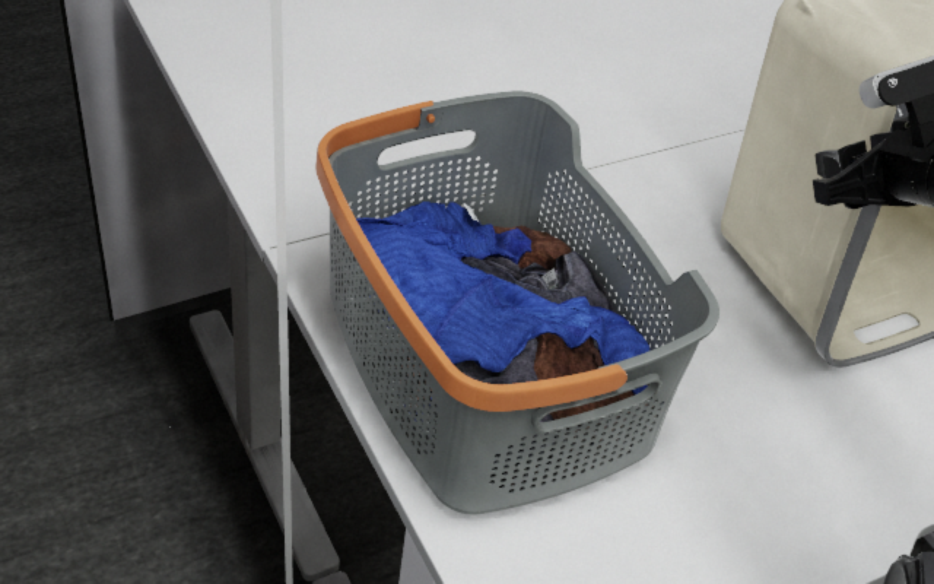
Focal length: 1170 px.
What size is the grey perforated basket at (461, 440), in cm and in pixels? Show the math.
True size ≈ 40.9 cm
Edge pixels: (420, 102), (608, 477)
Size in pixels = √((608 - 420)² + (477 - 102)²) = 419 px
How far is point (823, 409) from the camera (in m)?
1.20
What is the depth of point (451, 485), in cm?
102.6
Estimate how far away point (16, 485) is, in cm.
189.7
